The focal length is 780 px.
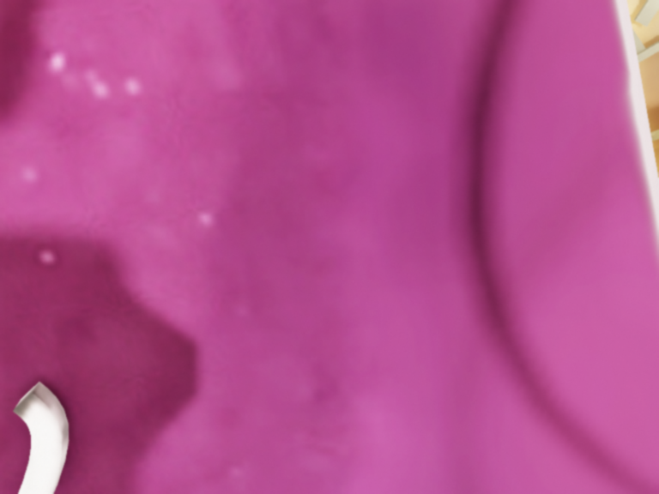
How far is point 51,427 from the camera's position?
16.6 cm

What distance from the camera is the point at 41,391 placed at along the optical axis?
166 mm

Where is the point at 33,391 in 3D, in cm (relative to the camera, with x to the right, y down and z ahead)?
(-6.3, 3.0, 16.4)

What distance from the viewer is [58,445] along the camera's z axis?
0.168 meters

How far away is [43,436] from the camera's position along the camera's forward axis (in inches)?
6.59

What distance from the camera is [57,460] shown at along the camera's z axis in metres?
0.169

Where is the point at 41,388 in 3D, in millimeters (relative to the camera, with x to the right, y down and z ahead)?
(-62, 30, 167)

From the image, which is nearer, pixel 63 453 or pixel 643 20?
pixel 63 453

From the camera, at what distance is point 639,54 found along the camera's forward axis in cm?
59.7

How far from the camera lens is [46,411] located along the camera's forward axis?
6.50 inches

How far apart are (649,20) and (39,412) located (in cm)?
56.4

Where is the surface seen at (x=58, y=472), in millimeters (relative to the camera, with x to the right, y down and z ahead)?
(-60, 50, 171)

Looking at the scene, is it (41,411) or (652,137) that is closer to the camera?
(41,411)

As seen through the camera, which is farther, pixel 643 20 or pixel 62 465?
pixel 643 20

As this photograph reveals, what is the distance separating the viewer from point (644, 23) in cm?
59.3

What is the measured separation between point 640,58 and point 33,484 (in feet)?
1.836

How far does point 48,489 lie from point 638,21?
0.562m

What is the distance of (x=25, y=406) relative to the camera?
165 mm
